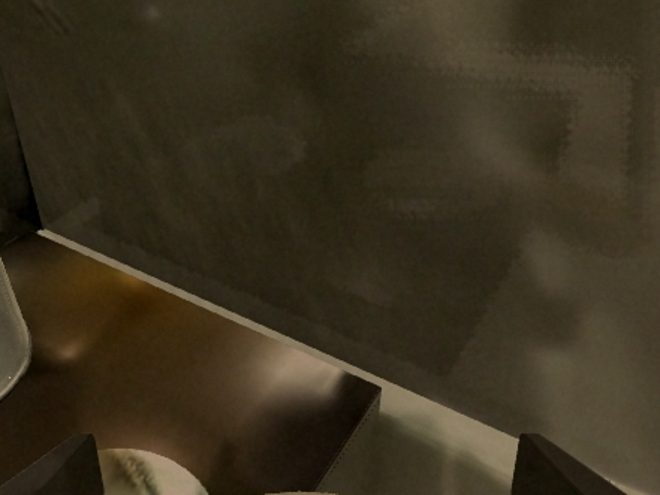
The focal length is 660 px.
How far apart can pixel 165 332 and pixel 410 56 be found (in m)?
0.136

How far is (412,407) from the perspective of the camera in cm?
24.9

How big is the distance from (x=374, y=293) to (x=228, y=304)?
77mm

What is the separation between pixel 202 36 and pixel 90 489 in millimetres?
158

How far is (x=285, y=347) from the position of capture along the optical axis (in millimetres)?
244

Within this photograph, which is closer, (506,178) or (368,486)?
(506,178)

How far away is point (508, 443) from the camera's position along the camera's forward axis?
9.39 inches

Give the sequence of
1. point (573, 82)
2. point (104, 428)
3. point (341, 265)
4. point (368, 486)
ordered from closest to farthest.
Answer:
point (573, 82) < point (104, 428) < point (341, 265) < point (368, 486)

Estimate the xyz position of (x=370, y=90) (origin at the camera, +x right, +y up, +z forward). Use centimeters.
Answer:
(1.2, 4.7, 19.6)

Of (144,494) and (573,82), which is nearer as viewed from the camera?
(573,82)

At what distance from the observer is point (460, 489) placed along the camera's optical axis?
24.7 centimetres

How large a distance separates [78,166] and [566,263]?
0.208 m

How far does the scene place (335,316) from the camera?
0.255 m

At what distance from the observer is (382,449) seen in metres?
0.258

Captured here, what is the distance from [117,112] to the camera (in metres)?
0.257

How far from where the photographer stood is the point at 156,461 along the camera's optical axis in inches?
7.86

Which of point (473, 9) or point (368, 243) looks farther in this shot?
point (368, 243)

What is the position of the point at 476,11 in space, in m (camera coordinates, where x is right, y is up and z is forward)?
(0.037, 0.060, 0.169)

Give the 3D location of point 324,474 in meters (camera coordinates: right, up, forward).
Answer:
(-0.002, -0.069, 0.202)

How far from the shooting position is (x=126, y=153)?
26.8 cm

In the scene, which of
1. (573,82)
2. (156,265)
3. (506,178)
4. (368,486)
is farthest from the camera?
(156,265)

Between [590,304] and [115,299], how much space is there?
0.174 m

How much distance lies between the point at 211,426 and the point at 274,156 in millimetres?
93
